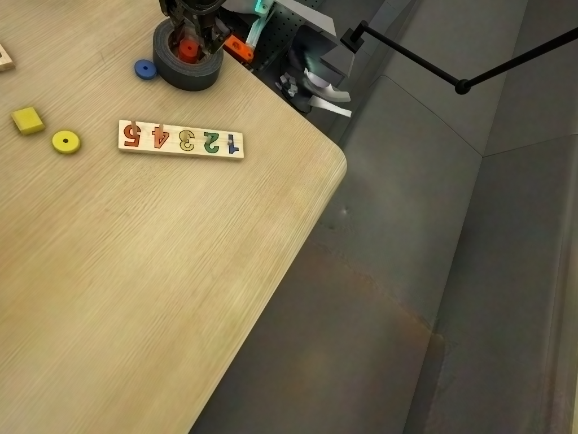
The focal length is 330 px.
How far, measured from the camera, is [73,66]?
0.569m

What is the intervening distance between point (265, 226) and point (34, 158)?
38.7 cm

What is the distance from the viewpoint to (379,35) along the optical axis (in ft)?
2.839

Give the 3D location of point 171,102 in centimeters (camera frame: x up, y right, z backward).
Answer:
(21.7, -22.2, -62.1)

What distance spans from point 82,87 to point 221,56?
0.250 m

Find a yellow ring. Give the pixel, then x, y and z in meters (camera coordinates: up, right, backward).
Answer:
(58, 144), at (0.114, -0.366, -0.520)

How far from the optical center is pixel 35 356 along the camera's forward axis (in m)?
0.453

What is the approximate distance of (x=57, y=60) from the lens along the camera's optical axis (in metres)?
0.562

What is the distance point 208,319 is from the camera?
0.549 m

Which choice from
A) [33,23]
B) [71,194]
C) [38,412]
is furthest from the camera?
[33,23]

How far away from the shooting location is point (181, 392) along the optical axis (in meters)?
0.508

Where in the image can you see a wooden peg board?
[169, 140]

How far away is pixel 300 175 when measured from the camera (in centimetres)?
68.7

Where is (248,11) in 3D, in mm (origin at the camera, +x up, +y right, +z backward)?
(496, -99, -790)

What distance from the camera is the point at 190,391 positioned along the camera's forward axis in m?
0.513

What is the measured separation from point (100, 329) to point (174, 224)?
19.3 centimetres

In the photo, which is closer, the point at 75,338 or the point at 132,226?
the point at 75,338

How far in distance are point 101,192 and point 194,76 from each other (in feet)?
0.863

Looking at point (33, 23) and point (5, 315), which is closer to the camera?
point (5, 315)

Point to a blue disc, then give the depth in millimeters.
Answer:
(144, 67), 610 millimeters
